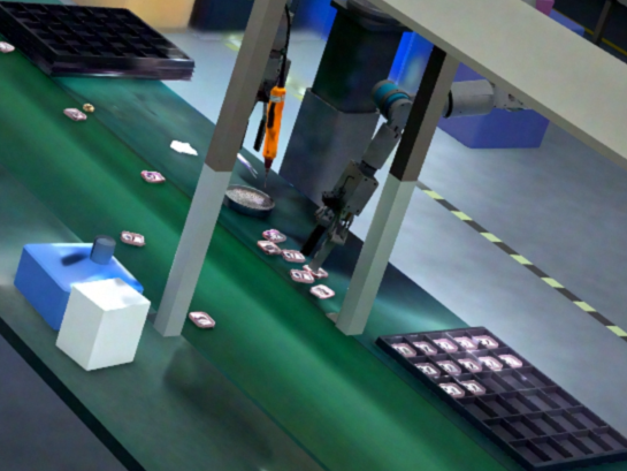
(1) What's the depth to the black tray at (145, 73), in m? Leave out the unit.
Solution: 4.67
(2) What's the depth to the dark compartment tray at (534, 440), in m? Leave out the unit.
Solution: 3.54
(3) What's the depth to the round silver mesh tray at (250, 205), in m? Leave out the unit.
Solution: 4.14
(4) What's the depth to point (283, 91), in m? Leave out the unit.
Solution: 4.11
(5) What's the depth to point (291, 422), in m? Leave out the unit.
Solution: 3.33
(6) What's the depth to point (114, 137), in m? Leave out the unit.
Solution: 4.28
